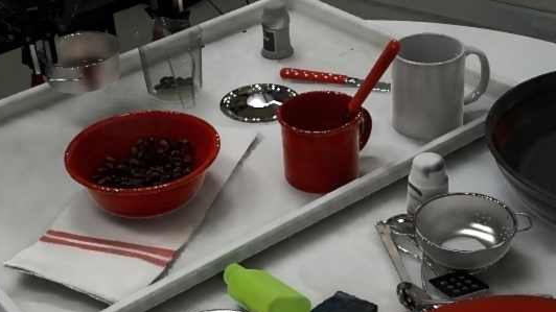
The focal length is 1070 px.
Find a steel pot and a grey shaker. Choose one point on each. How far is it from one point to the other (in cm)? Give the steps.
Steel pot: at (78, 63), depth ~ 128.9 cm
Grey shaker: at (277, 39), depth ~ 138.4 cm
Gap across the image ~ 24.8 cm
Depth gap = 138.4 - 128.9 = 9.5 cm
Total distance = sqrt(gap across the image**2 + depth gap**2) = sqrt(24.8**2 + 9.5**2) = 26.6 cm
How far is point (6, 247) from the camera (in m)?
1.082
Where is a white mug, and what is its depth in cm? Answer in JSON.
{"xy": [437, 85], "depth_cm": 115.3}
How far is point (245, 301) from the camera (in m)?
0.935
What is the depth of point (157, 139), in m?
1.179
